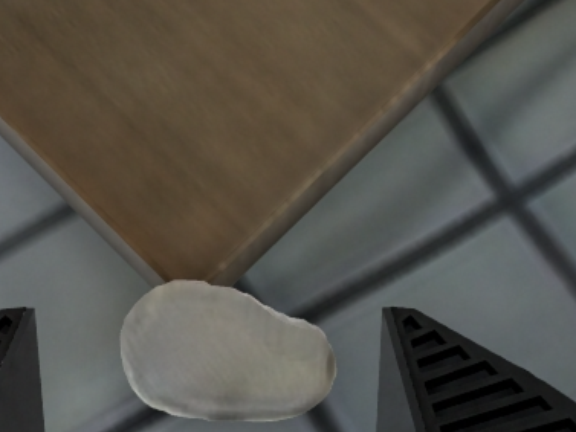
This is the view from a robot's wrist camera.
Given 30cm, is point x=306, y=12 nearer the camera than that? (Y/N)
Y
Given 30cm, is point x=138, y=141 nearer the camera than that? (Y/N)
Y
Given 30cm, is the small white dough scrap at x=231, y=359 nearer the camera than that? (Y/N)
Y
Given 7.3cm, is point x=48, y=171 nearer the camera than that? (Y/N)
N
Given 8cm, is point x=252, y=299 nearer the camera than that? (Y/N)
N
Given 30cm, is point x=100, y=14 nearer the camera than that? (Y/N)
Y
